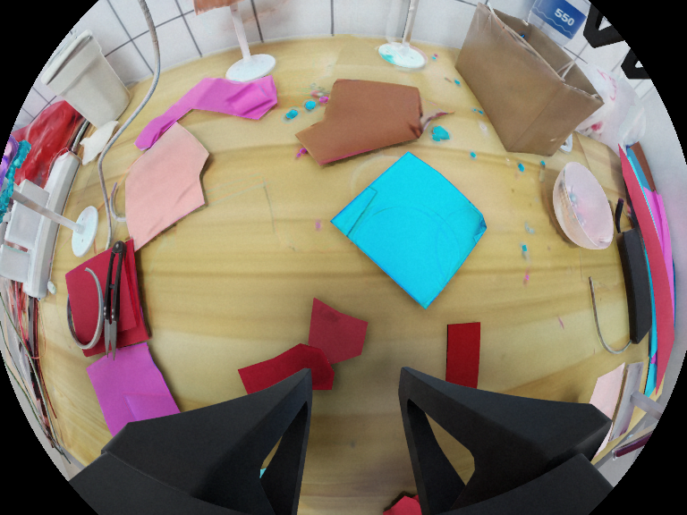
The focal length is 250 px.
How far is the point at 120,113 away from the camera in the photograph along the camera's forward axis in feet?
0.696

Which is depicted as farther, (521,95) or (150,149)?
(150,149)

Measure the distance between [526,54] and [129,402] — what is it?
1.557 ft

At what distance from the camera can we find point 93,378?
13.1 centimetres

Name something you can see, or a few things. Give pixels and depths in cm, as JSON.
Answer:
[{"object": "brown paper bag", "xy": [530, 113], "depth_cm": 14.7}, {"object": "bright blue sheet", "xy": [432, 232], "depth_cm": 17.1}, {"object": "brown paper sheet", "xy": [366, 120], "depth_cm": 19.2}, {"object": "magenta scrap", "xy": [237, 99], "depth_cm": 19.9}, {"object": "red paper scrap", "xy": [328, 322], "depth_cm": 15.8}, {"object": "white lidded container", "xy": [119, 93], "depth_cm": 19.1}]

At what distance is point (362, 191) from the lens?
178 mm

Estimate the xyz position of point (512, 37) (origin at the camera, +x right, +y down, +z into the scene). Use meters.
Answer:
(0.160, -0.209, 0.123)

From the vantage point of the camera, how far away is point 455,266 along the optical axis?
165 mm

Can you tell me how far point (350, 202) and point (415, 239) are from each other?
0.054 m

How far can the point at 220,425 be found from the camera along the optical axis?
3.1 centimetres

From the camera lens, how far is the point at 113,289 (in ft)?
0.486

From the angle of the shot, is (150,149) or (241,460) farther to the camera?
(150,149)

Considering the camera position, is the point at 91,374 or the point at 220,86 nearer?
the point at 91,374

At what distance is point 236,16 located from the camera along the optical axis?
14.4cm

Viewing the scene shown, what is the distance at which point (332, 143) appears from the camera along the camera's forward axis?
184 mm

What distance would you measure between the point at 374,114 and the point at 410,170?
0.212 feet

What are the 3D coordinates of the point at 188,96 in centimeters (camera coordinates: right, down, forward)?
(-18.6, -19.3, 20.6)

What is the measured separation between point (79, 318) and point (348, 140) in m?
0.324
